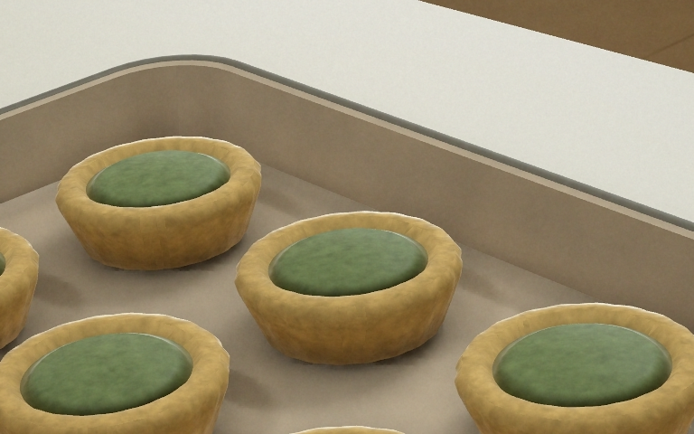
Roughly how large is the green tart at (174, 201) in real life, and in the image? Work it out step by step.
True size ≈ 4.6 cm
Endpoints: (62, 214), (259, 192)
Size in pixels = √((259 − 62)² + (214 − 192)²) = 198 px
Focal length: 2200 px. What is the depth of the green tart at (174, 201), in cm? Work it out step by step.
Depth = focal length × true size ÷ size in pixels = 2200 × 4.6 ÷ 198 = 51.1 cm
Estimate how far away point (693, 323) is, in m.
0.460
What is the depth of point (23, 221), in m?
0.548
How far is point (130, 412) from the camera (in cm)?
42.3
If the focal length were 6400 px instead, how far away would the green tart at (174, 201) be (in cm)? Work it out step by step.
Depth = focal length × true size ÷ size in pixels = 6400 × 4.6 ÷ 198 = 148.7 cm
